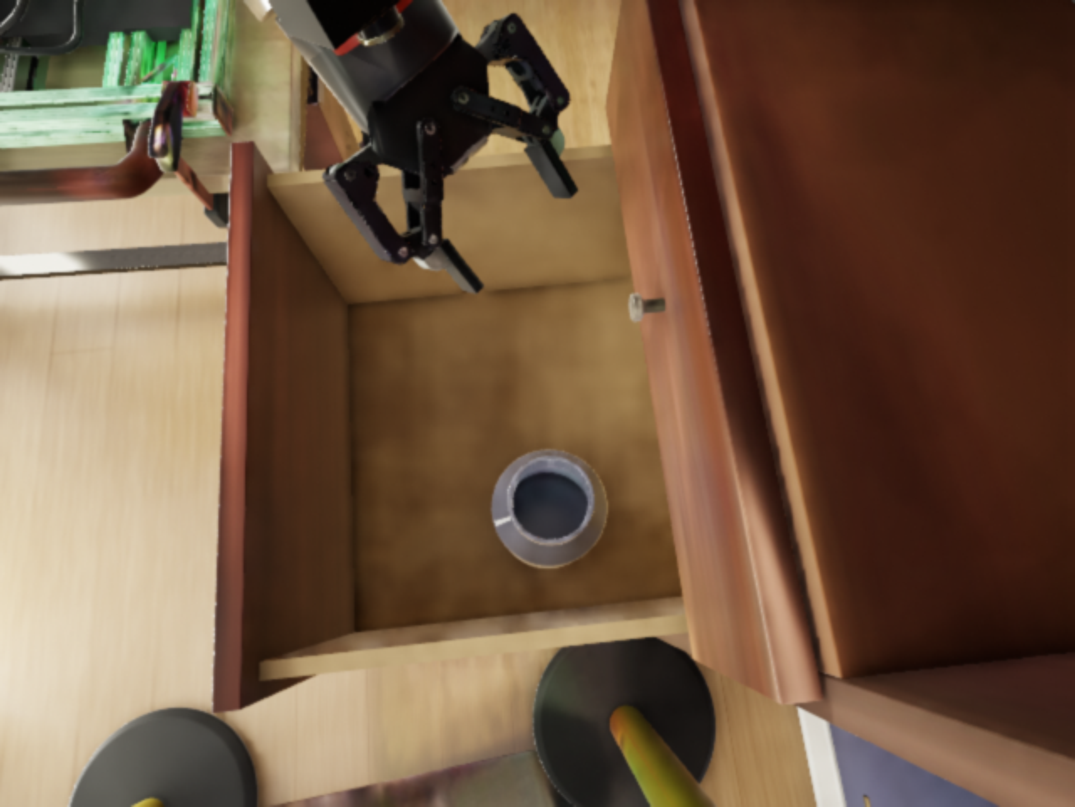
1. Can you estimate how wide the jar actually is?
about 0.085 meters
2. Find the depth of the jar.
about 0.558 meters
